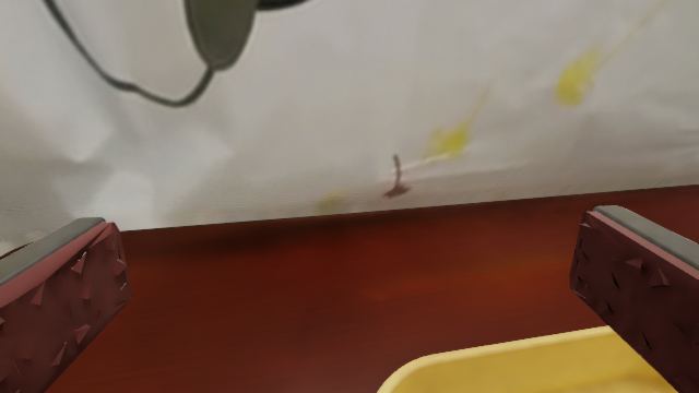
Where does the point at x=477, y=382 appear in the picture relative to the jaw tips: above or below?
below
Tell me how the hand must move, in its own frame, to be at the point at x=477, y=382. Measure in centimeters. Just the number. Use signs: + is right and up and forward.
7.7, -14.3, 11.3
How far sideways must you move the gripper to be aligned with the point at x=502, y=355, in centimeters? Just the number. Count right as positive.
8.8
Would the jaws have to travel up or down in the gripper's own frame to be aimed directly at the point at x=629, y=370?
down
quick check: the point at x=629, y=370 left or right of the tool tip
right
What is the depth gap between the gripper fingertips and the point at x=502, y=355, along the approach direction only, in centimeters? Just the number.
11.1
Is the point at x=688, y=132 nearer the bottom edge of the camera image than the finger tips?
no
